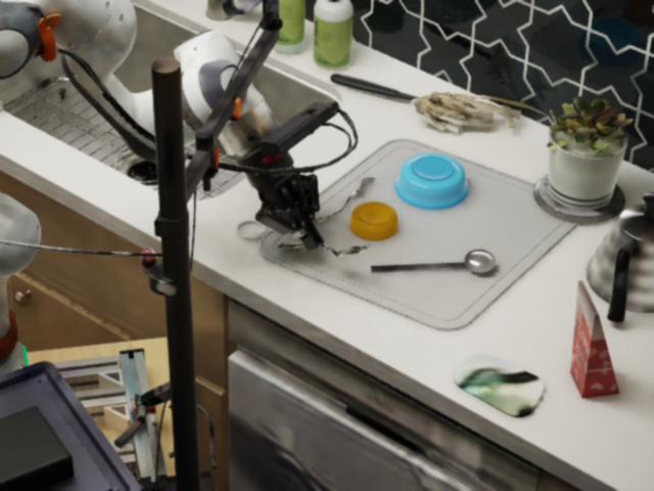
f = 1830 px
The depth of the red box at (590,347) is 248 centimetres.
The dish brush at (458,107) and the sink grid rack at (60,91) differ in depth, and the closer of them is the dish brush.
Depth comparison of point (548,386) and the green hand soap bottle at (333,42): the farther is the green hand soap bottle at (333,42).
Measured from the camera, the closer of point (181,303) and the blue bowl at (437,184) is point (181,303).
In this image, the depth of the potted plant at (594,136) is roughly 284 centimetres.
